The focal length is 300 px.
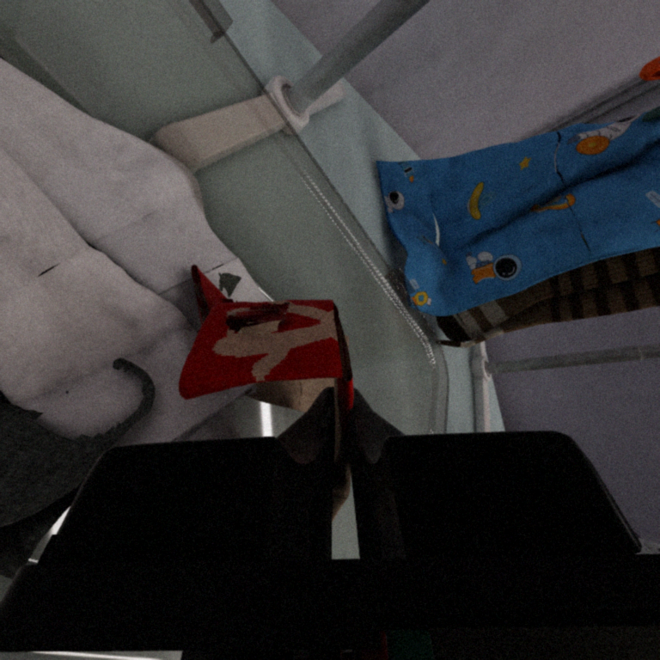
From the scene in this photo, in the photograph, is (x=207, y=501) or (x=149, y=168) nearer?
(x=207, y=501)

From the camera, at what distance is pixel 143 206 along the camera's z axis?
0.618 feet

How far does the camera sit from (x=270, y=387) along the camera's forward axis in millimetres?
196

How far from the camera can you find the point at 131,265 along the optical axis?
174mm

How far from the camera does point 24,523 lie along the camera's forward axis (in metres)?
0.108

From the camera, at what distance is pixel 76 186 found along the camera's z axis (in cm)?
16.2

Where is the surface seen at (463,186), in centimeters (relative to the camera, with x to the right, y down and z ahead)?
(20.7, -22.1, 46.9)

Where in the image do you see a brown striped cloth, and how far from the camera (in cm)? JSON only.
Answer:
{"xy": [557, 309], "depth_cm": 41.7}

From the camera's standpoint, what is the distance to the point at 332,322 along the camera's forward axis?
13.1cm

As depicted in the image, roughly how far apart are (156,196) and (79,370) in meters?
0.117

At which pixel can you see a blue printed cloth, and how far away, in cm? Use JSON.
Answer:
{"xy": [522, 203], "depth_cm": 41.0}

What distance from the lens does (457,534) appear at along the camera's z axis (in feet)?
0.084

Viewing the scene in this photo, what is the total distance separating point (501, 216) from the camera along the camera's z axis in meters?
0.435

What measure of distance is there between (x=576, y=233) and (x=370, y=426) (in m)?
0.416

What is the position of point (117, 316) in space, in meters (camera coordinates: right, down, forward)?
(-0.111, -0.007, 0.159)

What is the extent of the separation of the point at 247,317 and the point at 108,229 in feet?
0.367

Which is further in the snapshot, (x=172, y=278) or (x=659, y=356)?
(x=659, y=356)

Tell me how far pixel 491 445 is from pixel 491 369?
676mm
